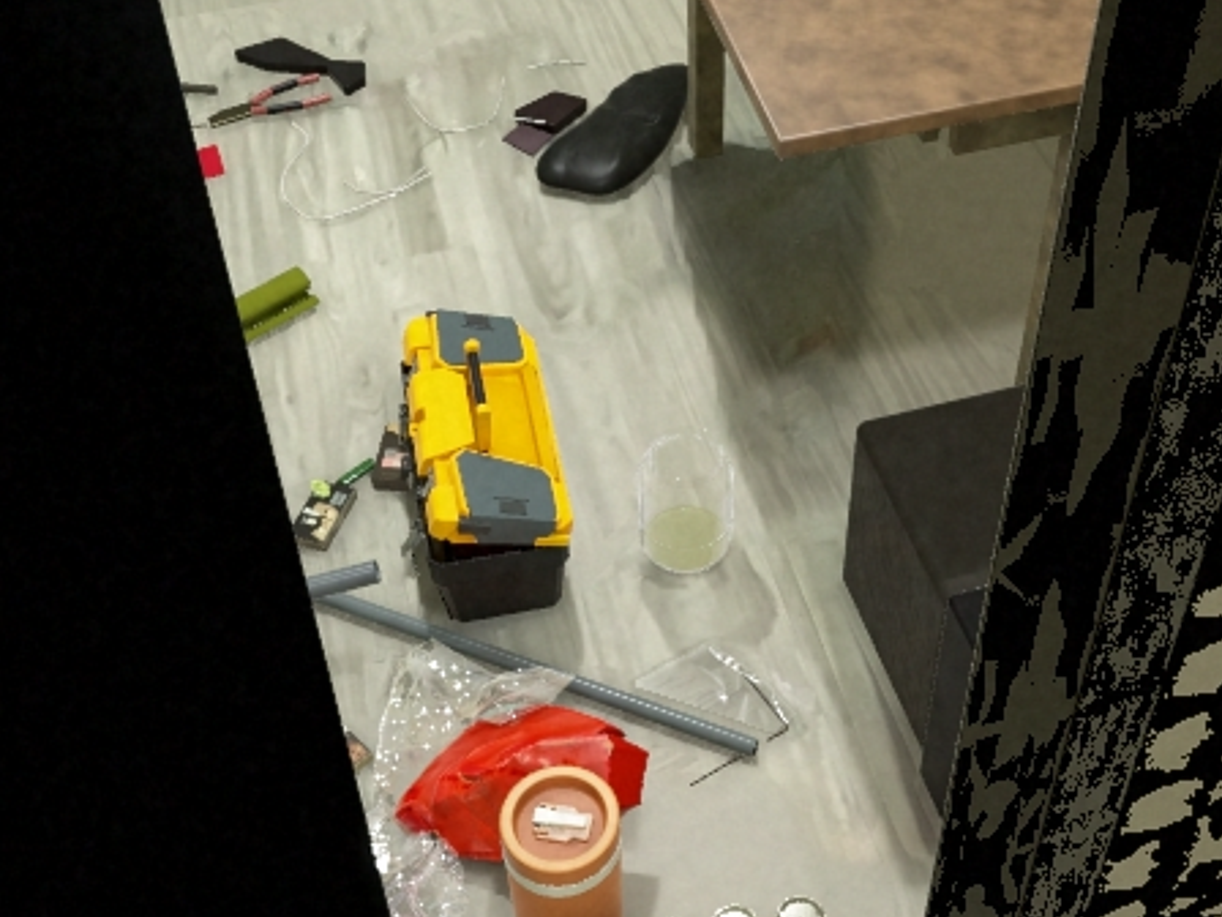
(1) What's the overall length of the black yellow toolbox at (484, 446)? Answer in a sentence.
Solution: A ruler laid along the black yellow toolbox at (484, 446) would read about 0.39 metres.
(2) The black yellow toolbox at (484, 446) less wide than 0.4 metres? Reply YES or NO.
Solution: YES.
(3) Could you figure out which of the black yellow toolbox at (484, 446) and the black pouch at (606, 159) is farther away? Answer in a sentence.
Solution: Of the black yellow toolbox at (484, 446) and the black pouch at (606, 159), the one farther from the camera is the black pouch.
(4) Find the depth of the clear glass at (669, 514). Use a full sentence.
Solution: The distance between the camera and the clear glass at (669, 514) comes out to 2.15 metres.
